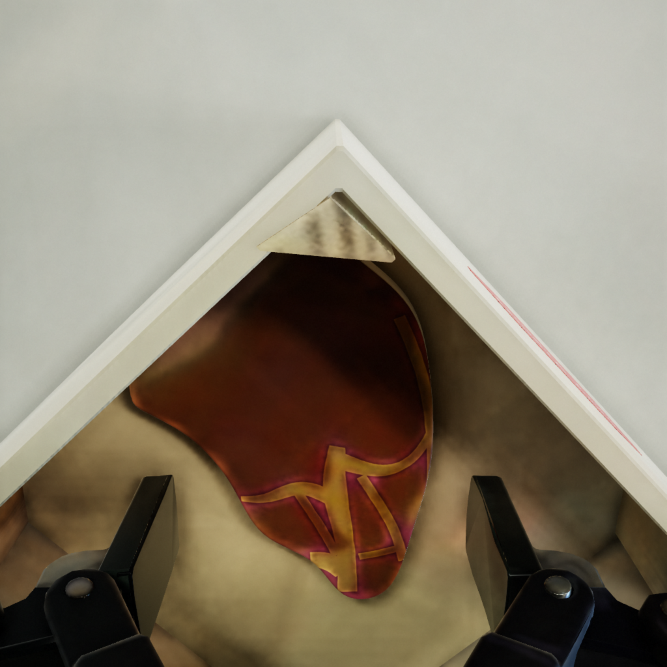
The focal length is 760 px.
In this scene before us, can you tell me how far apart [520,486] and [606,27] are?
109 millimetres

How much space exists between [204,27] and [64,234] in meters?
0.056

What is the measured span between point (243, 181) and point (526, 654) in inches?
4.40

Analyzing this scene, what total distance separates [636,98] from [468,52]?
3.9cm

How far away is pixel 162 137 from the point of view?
0.548 feet

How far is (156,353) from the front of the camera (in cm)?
11.7

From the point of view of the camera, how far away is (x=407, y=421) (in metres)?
0.174

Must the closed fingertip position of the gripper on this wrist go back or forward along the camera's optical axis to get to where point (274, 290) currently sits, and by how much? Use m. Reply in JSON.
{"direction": "back", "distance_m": 0.025}

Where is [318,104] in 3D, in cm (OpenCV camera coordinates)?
(-0.3, -5.0, 16.5)

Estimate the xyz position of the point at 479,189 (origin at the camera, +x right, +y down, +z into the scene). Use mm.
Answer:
(33, -33, 171)

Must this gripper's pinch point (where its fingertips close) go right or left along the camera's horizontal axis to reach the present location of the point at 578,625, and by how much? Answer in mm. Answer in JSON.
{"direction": "right", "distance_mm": 43}

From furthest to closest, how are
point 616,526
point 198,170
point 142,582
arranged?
point 616,526, point 198,170, point 142,582

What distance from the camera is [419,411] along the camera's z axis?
0.174 metres

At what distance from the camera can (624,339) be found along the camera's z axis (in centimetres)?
18.4

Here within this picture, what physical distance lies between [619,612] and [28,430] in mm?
113

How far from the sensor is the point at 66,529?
0.194m

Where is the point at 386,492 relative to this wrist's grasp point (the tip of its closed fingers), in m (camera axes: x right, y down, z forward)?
(0.015, -0.001, -0.007)

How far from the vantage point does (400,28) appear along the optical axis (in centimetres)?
16.0

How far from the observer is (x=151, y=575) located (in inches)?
6.09

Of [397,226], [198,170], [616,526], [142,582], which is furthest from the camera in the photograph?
[616,526]

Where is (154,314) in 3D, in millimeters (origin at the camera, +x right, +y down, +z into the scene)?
(-29, -3, 124)

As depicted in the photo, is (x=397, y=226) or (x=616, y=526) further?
(x=616, y=526)

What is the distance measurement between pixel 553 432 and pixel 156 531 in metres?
0.097

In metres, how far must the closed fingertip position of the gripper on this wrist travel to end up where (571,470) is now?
0.063

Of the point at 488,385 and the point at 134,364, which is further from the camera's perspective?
the point at 488,385

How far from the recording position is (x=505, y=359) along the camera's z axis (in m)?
0.118

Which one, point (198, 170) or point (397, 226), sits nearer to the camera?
point (397, 226)
